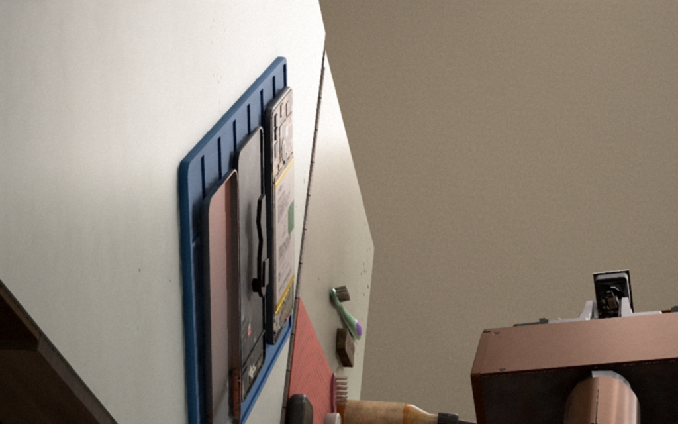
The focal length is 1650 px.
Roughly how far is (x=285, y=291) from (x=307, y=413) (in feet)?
0.409

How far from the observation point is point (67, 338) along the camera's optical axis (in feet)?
2.262

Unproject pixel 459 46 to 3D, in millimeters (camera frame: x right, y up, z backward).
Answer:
(196, 268, -2678)

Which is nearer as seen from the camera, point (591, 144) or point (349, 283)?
point (349, 283)

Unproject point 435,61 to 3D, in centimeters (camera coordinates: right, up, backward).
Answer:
(15.6, 24.4, -267.1)

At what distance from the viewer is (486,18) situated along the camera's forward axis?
8.848 feet

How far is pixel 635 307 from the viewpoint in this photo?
2.433 m

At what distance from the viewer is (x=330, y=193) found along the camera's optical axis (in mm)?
1361

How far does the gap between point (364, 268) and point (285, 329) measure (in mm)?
425

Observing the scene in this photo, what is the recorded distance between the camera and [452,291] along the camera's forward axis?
2.480 metres

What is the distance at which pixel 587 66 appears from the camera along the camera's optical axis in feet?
8.637

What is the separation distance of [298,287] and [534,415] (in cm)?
27.8

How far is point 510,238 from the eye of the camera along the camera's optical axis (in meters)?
2.509

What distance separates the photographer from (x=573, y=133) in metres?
2.580

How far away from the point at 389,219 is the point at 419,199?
57 mm

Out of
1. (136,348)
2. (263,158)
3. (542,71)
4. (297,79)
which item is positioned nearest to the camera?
(136,348)

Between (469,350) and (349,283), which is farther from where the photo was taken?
(469,350)
